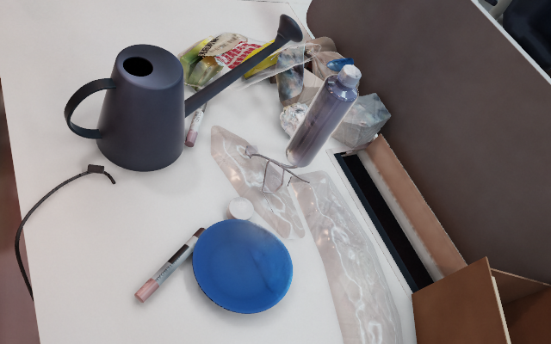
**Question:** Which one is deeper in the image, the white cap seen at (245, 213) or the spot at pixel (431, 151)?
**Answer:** the spot at pixel (431, 151)

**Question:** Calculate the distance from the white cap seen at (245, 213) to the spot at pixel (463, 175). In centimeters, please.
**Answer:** 40.3 cm

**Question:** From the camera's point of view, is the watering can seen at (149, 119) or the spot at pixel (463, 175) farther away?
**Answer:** the spot at pixel (463, 175)

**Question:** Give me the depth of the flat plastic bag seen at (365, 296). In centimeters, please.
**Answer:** 63.9 cm

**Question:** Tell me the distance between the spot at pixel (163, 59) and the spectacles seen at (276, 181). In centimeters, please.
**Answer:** 26.8 cm

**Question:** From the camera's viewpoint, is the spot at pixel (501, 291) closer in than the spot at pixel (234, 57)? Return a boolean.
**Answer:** true

